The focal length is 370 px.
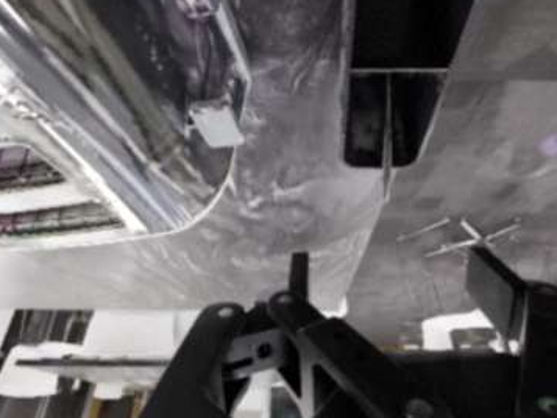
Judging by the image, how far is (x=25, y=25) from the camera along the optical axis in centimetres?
14.0

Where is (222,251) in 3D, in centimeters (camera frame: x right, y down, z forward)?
(-10.6, 8.3, 72.3)

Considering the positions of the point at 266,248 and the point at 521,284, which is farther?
the point at 266,248

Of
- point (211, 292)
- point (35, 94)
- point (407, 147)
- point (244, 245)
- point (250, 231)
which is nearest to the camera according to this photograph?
point (35, 94)

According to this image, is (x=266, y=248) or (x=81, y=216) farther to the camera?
(x=266, y=248)

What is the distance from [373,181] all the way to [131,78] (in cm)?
37.5

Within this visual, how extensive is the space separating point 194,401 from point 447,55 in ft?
0.695

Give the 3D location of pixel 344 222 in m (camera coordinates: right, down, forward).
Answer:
(0.109, 0.022, 0.601)

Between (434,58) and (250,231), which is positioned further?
(250,231)

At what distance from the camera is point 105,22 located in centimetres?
16.0

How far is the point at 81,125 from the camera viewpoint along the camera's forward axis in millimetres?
176

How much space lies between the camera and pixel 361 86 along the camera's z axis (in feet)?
1.072

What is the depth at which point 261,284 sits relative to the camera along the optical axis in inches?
35.00

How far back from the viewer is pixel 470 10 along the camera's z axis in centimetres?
17.1

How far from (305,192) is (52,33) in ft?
1.321

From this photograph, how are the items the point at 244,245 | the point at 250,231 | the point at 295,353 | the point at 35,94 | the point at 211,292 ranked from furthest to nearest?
1. the point at 211,292
2. the point at 244,245
3. the point at 250,231
4. the point at 35,94
5. the point at 295,353

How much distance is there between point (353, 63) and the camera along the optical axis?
210mm

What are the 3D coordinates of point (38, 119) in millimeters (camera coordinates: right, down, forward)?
(-103, -39, 169)

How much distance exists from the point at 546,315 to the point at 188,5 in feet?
0.761

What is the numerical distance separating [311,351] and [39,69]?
0.147 meters

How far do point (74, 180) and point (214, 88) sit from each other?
10.5 centimetres

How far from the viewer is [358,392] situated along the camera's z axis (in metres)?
0.076

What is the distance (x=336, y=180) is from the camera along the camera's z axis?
49.7cm
